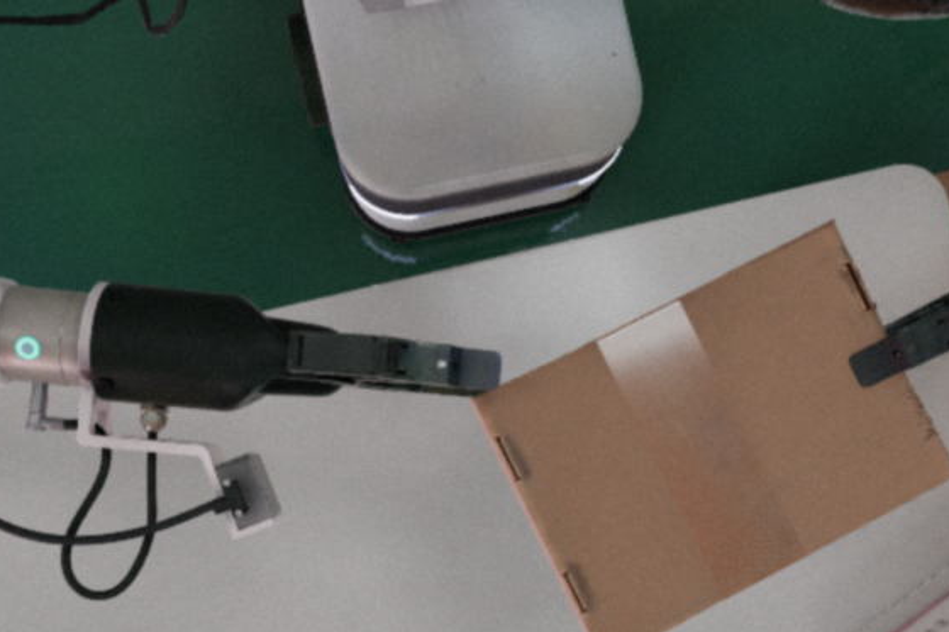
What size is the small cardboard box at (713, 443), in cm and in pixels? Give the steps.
Physical size ≈ 21.6 cm
Edge pixels: (534, 533), (855, 374)
Apparent size = sqrt((855 - 534)^2 + (533 - 374)^2) = 358 px
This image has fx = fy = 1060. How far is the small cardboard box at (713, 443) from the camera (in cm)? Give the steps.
Depth = focal length * physical size / apparent size = 1060 * 21.6 / 358 = 64.0 cm
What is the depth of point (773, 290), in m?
0.637
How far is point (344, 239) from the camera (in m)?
1.699
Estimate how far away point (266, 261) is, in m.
1.689
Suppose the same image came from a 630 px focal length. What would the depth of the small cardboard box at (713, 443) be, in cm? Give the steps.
Depth = focal length * physical size / apparent size = 630 * 21.6 / 358 = 38.0 cm
